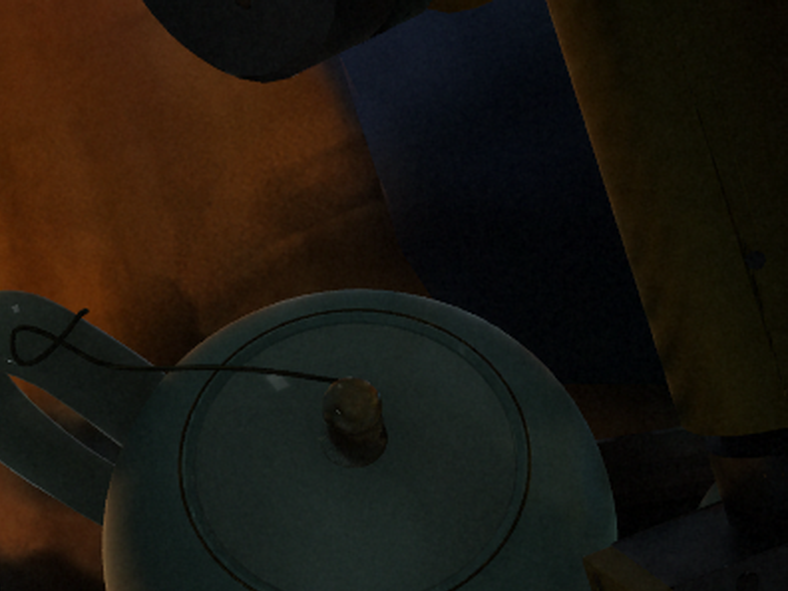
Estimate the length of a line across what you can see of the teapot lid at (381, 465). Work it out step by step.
Actual size ~ 6.5 cm
Endpoints: (195, 465), (515, 465)
Size in the image = 515 - 195 = 320 px
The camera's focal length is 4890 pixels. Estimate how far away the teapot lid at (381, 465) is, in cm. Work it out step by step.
Distance from the camera = focal length * actual size / size in the image = 4890 * 6.5 / 320 = 99.3 cm
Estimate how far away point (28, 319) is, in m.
1.033
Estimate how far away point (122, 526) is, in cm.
101.4
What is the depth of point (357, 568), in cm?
98.6
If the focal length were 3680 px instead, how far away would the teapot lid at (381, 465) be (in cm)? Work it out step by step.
Distance from the camera = focal length * actual size / size in the image = 3680 * 6.5 / 320 = 74.8 cm
